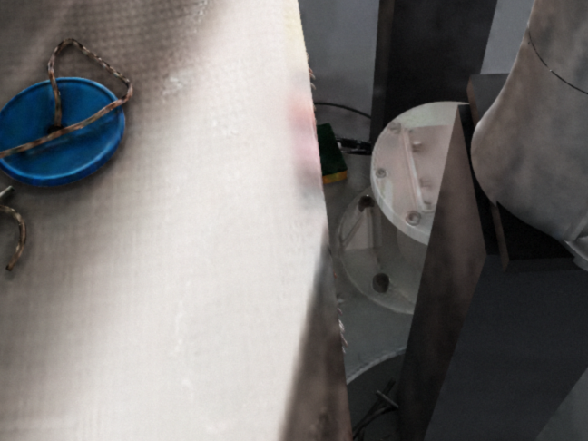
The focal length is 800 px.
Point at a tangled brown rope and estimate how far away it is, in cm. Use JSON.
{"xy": [53, 81], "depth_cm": 66.4}
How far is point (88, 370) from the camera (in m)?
0.533
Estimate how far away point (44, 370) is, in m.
0.534
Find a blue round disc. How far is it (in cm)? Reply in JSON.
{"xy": [76, 148], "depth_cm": 63.2}
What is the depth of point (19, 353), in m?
0.542
